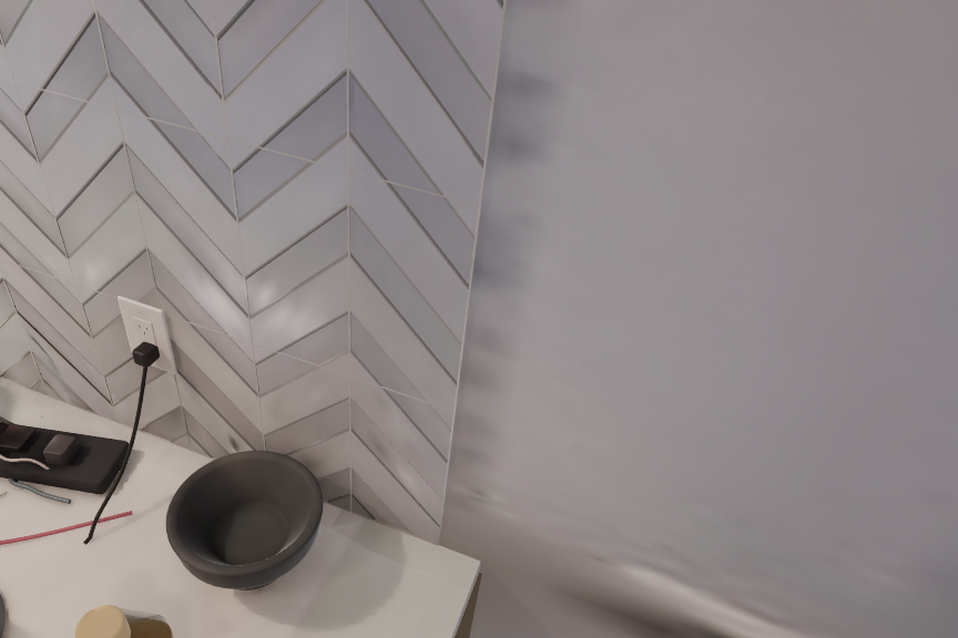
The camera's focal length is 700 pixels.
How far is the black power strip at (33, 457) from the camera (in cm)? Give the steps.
Physical size ~ 10.7 cm
Opposite edges: (27, 490), (40, 427)
Apparent size = sqrt((40 - 27)**2 + (490 - 427)**2) = 64 px
Distance from the camera = focal length * physical size / apparent size = 700 * 10.7 / 64 = 117.0 cm
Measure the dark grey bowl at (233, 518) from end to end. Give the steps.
Physical size ~ 20.4 cm
Opposite edges: (181, 561), (313, 474)
Apparent size = sqrt((313 - 181)**2 + (561 - 474)**2) = 158 px
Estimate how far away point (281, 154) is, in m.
0.766
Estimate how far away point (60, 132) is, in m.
0.864
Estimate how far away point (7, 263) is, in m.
1.056
